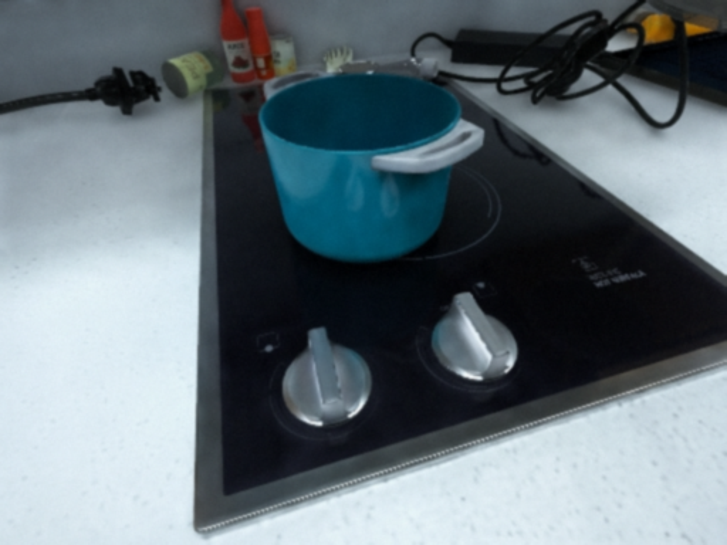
> Compute the real length of the green yellow container located at [205, 65].
[1] 110 millimetres [2] 47 millimetres [3] 72 millimetres
[3] 72 millimetres
> whats closer to the camera the teal pot or the green yellow container located at [205, 65]
[1] the green yellow container [2] the teal pot
[2] the teal pot
> How much is the width of the teal pot?
[1] 100 millimetres [2] 189 millimetres
[1] 100 millimetres
> Before I pick it up, is the stove knob located at [311, 379] wider than 20 millimetres?
[1] No [2] Yes
[2] Yes
> Let me know the depth of the stove knob located at [311, 379].
[1] 516 millimetres [2] 361 millimetres [3] 177 millimetres [4] 252 millimetres
[3] 177 millimetres
